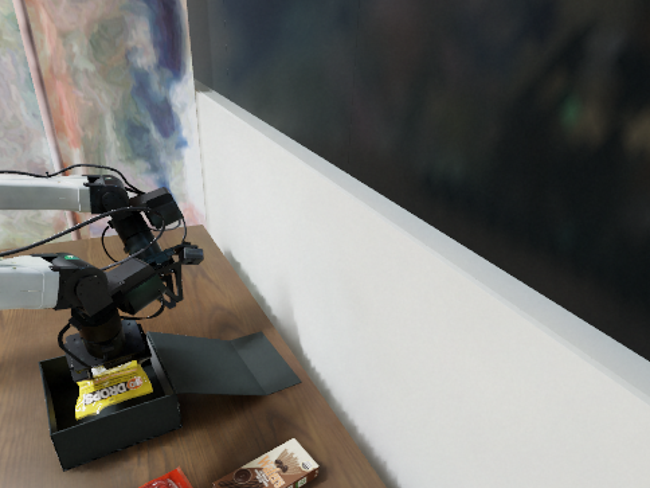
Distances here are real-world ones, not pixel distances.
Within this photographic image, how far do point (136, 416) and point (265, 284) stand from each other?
62.1 cm

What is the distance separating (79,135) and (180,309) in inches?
30.58

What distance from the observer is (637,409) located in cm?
38.6

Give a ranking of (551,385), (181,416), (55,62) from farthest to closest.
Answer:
(55,62), (181,416), (551,385)

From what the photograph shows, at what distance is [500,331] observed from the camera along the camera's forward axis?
53.1 centimetres

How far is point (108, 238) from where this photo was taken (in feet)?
4.952

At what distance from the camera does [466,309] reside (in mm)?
581

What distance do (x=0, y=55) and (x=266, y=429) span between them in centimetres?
130.7

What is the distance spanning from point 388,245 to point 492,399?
28.2 centimetres

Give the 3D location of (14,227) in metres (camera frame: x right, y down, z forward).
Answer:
(-0.992, -0.041, 1.622)

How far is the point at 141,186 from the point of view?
5.703 feet

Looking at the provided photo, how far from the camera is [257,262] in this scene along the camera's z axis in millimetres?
1395

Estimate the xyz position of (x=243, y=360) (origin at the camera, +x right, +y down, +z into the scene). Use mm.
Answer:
(-169, 254, 997)

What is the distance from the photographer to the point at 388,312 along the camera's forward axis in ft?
2.489

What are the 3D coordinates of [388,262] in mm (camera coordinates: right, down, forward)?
(105, 32, 737)

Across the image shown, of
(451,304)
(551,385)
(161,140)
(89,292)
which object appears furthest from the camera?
(161,140)

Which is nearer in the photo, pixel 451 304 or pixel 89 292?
pixel 451 304

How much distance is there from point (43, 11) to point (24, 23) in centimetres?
6.2

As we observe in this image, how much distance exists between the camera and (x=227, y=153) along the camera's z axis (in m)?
1.484

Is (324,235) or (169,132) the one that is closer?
(324,235)

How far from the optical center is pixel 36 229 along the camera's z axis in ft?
5.410

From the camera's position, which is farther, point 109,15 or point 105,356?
point 109,15

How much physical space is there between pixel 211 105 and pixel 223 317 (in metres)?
0.745
